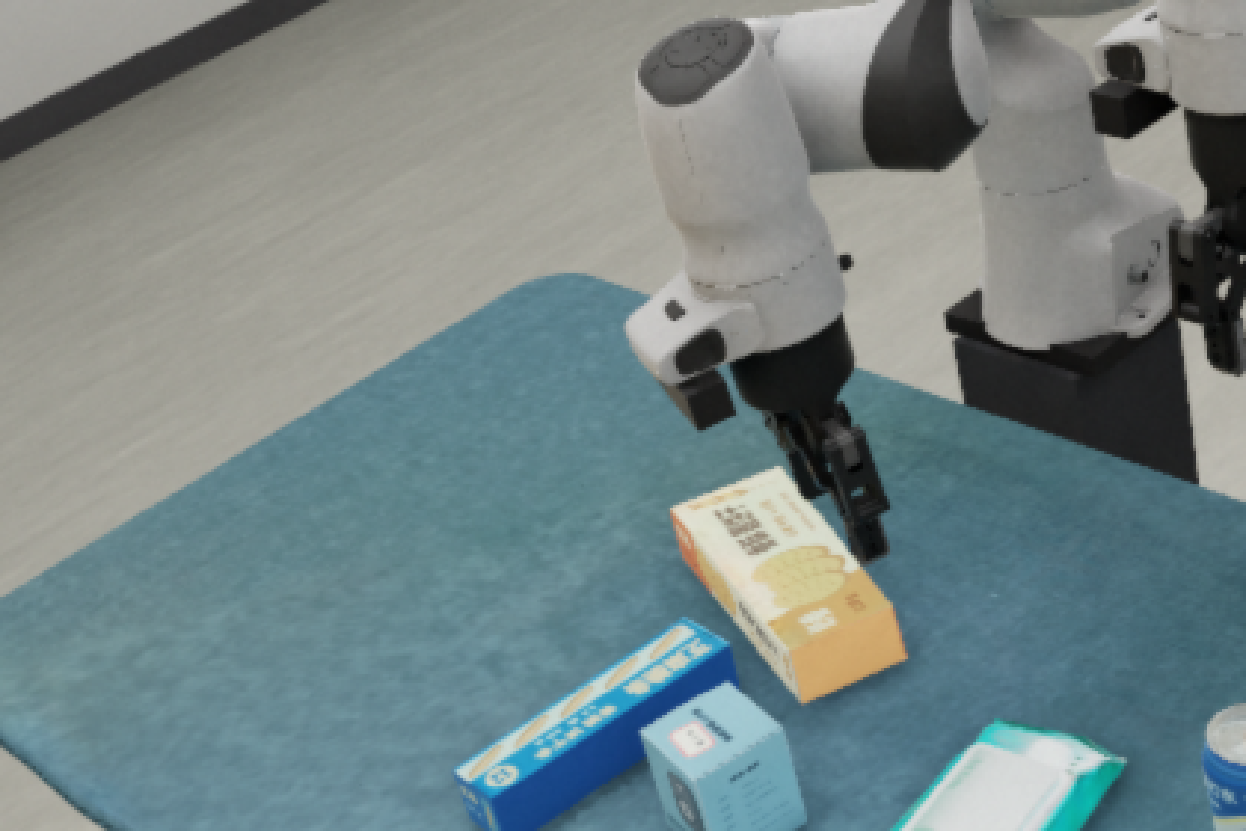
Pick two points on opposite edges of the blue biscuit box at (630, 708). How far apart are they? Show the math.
Actual size ≈ 21.7 cm
Opposite edges: (468, 817), (728, 644)
Size in the image = √((728 − 468)² + (817 − 644)²) = 312 px
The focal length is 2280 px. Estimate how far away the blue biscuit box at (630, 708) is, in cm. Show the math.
Distance = focal length × actual size / size in the image = 2280 × 21.7 / 312 = 158.6 cm
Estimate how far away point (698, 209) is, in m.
1.280
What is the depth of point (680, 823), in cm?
151.6
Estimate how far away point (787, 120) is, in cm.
128.1
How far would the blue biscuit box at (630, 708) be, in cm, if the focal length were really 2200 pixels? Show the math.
Distance = focal length × actual size / size in the image = 2200 × 21.7 / 312 = 153.0 cm
